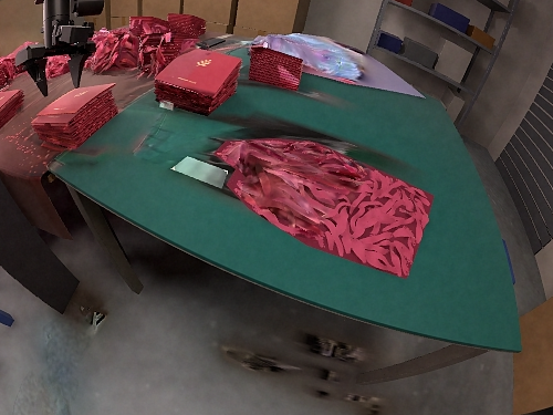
Query: Is the spot at pixel (116, 349) or the spot at pixel (147, 105) the nearer one? Use a full sentence.
Result: Between the spot at pixel (116, 349) and the spot at pixel (147, 105), the one that comes first in depth is the spot at pixel (147, 105).
Query: Tell me the distance from the viewpoint to the stool at pixel (8, 320). Use a full sentence.
Result: From the viewpoint of this photo, the stool at pixel (8, 320) is 18.9 in away.
Query: Work out how far the spot at pixel (118, 235) is from the camera's viewpoint. Use a full sentence.
Result: The camera is separated from the spot at pixel (118, 235) by 33.5 in.
Query: Which lies at the greater depth: the spot at pixel (10, 126) or the spot at pixel (467, 163)? Use a full sentence.
Result: Measured from the camera, the farther of the spot at pixel (10, 126) and the spot at pixel (467, 163) is the spot at pixel (467, 163).
Query: How much distance separates the camera from the spot at pixel (281, 49)? Use a full sentence.
Result: From the lens, the spot at pixel (281, 49) is about 28.9 in away.
